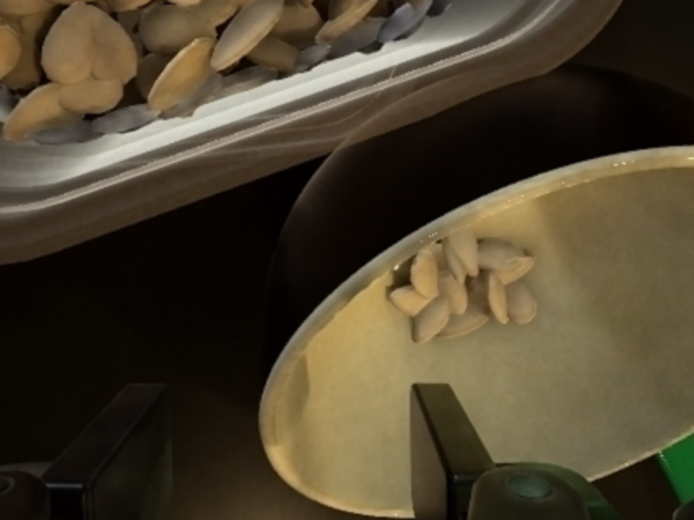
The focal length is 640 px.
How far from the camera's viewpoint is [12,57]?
0.122 m

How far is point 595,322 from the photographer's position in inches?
6.69

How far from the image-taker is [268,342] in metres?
0.108

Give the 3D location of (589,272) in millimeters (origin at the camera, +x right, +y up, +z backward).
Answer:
(64, -3, -169)

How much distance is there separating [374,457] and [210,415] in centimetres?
5.4

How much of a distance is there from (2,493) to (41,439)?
124mm

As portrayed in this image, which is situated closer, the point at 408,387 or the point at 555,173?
the point at 555,173

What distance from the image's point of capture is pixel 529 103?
0.312 feet

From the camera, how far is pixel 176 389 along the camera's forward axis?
0.596 feet

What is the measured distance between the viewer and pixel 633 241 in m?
0.159

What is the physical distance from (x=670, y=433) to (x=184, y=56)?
14.0 cm

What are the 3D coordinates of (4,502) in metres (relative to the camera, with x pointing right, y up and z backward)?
(-0.034, -0.024, -0.065)

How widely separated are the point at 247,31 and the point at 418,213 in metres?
0.059

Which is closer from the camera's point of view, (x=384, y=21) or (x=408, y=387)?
(x=384, y=21)

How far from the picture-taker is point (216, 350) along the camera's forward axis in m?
0.182

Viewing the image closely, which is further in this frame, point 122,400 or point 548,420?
point 548,420

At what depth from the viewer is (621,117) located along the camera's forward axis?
0.090 m
